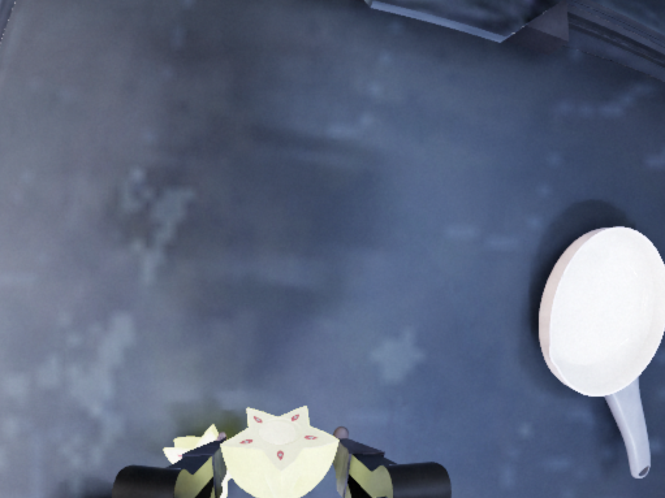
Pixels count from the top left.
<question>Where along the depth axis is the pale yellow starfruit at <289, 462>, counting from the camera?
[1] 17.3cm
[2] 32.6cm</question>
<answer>[1] 17.3cm</answer>
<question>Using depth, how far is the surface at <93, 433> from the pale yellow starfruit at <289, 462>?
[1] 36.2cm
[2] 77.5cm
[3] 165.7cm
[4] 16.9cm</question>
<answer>[4] 16.9cm</answer>
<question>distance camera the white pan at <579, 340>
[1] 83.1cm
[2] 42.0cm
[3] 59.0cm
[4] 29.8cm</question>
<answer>[4] 29.8cm</answer>
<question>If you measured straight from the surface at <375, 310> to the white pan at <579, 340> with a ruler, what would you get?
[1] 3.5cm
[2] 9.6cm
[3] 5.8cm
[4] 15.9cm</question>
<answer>[4] 15.9cm</answer>
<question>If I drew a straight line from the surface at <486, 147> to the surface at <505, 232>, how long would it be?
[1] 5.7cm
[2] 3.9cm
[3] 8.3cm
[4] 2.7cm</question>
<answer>[1] 5.7cm</answer>
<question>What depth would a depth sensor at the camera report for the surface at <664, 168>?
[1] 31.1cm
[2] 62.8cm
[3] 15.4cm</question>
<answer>[1] 31.1cm</answer>
